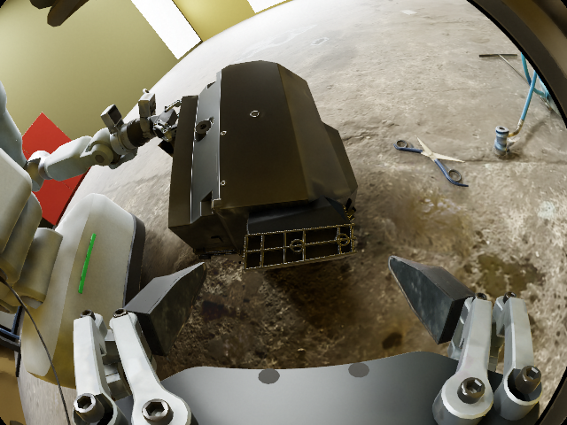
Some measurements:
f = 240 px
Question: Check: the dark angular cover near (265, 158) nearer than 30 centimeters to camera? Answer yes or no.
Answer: Yes

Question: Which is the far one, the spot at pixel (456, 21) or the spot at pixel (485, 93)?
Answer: The spot at pixel (456, 21)

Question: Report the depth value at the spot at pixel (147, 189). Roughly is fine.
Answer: Approximately 91 centimeters

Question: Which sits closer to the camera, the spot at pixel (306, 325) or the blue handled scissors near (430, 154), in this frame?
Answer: The spot at pixel (306, 325)

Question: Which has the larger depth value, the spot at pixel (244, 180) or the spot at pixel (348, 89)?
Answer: The spot at pixel (348, 89)

